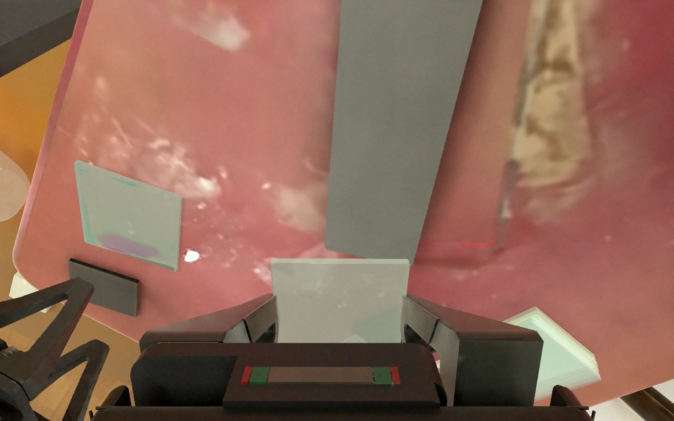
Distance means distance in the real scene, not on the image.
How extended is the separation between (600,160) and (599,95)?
0.035 metres

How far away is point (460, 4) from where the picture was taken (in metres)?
0.167

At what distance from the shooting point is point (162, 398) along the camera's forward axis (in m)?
0.106

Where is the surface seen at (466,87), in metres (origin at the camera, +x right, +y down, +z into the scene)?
(0.060, -0.057, 0.210)

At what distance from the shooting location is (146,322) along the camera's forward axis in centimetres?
38.7

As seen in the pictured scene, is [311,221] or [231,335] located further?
[311,221]

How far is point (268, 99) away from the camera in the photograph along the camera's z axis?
9.11 inches

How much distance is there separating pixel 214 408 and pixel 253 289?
0.247 meters

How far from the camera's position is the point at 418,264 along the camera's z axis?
0.944 ft

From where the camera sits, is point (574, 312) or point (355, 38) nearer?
point (355, 38)

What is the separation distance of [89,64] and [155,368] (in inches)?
7.67

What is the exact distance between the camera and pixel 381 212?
0.775ft

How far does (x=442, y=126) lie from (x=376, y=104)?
31mm

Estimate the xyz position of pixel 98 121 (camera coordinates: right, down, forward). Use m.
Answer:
(-0.137, -0.051, 0.259)

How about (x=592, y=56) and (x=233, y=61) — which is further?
(x=233, y=61)

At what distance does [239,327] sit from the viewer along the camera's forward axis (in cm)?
12.4

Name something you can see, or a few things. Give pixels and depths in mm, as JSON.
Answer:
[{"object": "greenish translucent sheet", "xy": [520, 315], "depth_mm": 298}, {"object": "greenish tile", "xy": [110, 212], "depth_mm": 300}]

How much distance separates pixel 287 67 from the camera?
0.717ft
